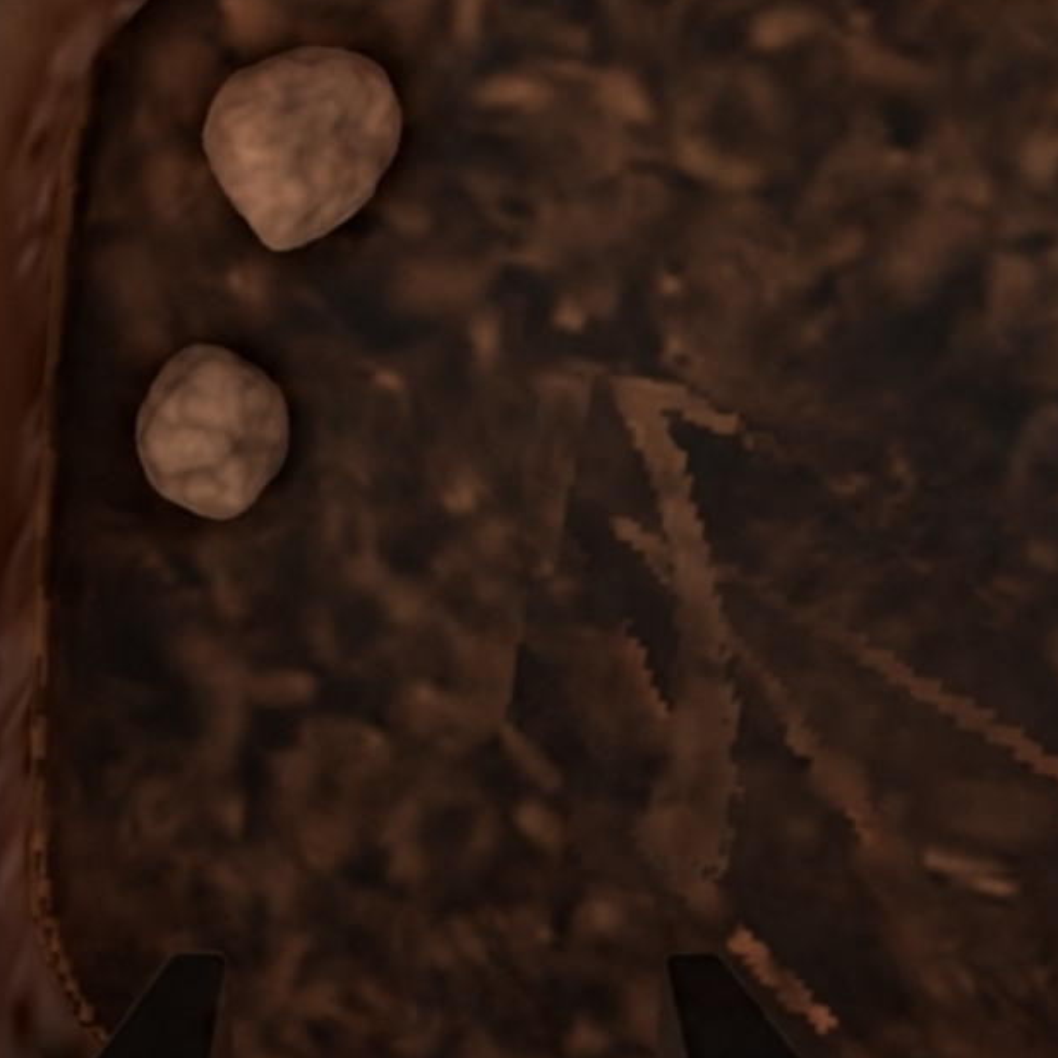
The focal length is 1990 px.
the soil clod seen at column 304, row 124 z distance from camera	23.8 centimetres.
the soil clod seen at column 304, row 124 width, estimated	2.4 centimetres.
